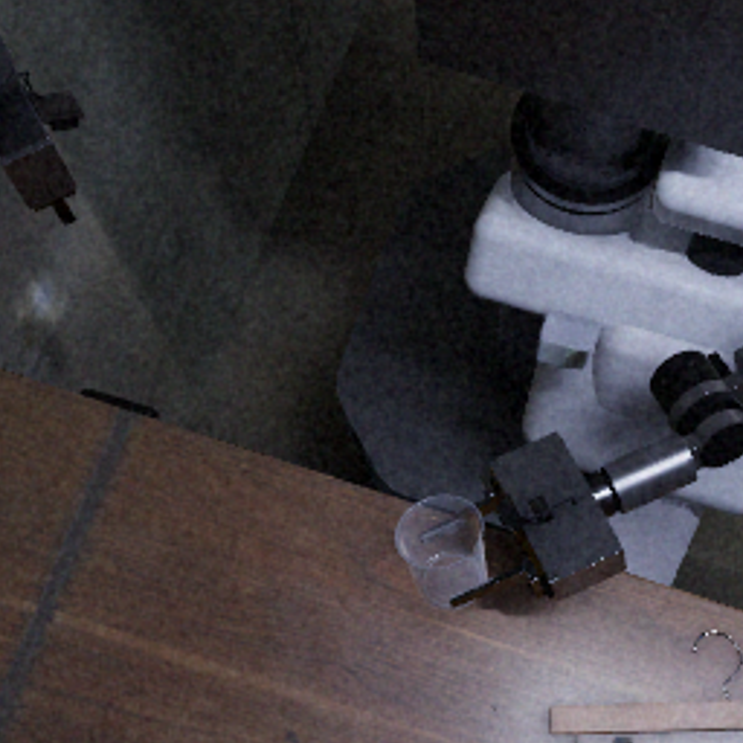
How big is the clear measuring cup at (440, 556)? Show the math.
True size ~ 10.7 cm
Opposite edges: (437, 496), (444, 608)
Apparent size = sqrt((444 - 437)**2 + (608 - 496)**2) = 112 px
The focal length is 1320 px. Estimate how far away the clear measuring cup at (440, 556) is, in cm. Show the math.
Depth = focal length * true size / apparent size = 1320 * 10.7 / 112 = 126.1 cm
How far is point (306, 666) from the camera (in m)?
1.290
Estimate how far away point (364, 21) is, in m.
2.501
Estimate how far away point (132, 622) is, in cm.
128.9
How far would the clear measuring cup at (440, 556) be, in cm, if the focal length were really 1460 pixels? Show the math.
Depth = focal length * true size / apparent size = 1460 * 10.7 / 112 = 139.5 cm
